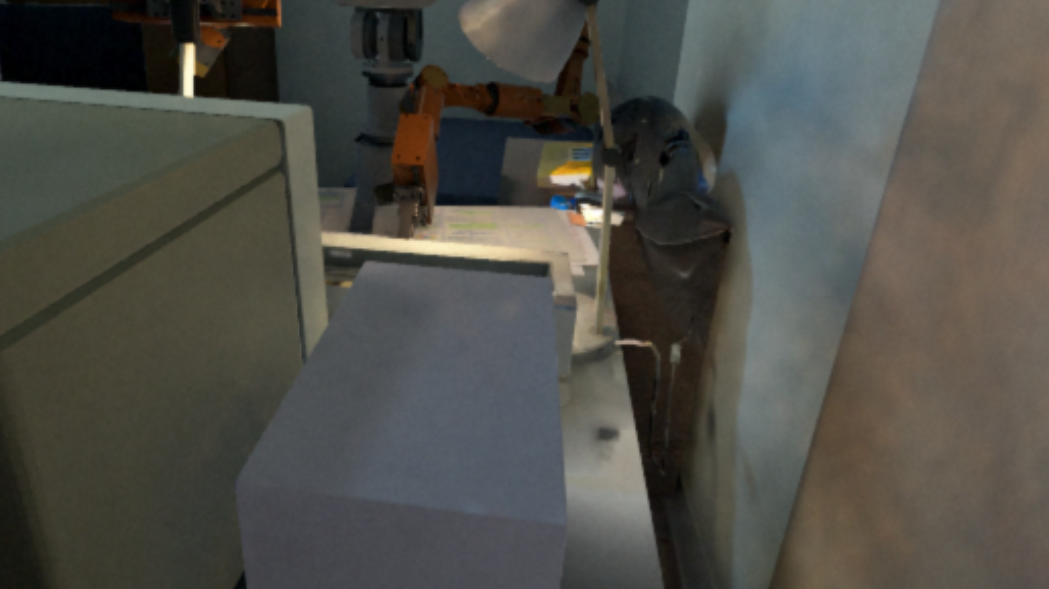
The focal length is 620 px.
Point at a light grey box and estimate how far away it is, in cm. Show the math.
Position in the image: (412, 418)
Opposite edges: (248, 457), (564, 457)
Span in pixels = 564 - 248 = 316 px
Physical span: about 14.4 cm
Distance = focal length * physical span / span in pixels = 620 * 14.4 / 316 = 28.3 cm
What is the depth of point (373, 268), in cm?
46.1
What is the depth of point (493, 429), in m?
0.302
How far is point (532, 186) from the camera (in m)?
1.456
